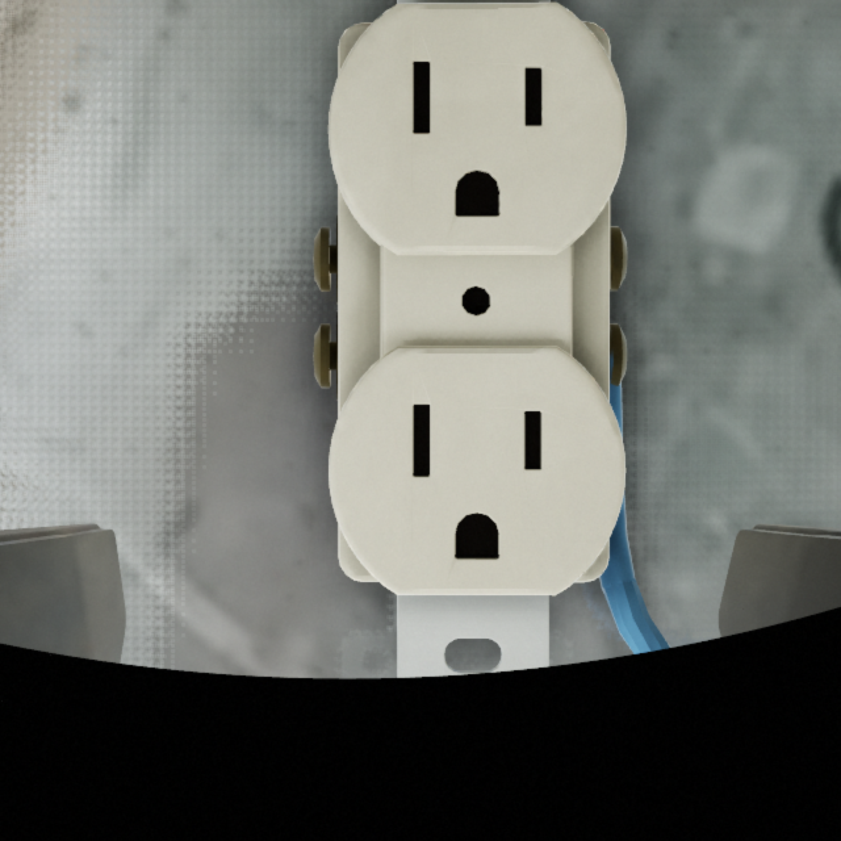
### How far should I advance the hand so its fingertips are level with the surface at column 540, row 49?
0.064m

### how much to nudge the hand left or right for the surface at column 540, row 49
right: 0.015m

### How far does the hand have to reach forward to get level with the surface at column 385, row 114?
0.059m

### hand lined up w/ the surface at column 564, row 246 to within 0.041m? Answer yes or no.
yes

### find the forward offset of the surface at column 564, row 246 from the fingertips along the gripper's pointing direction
0.050m

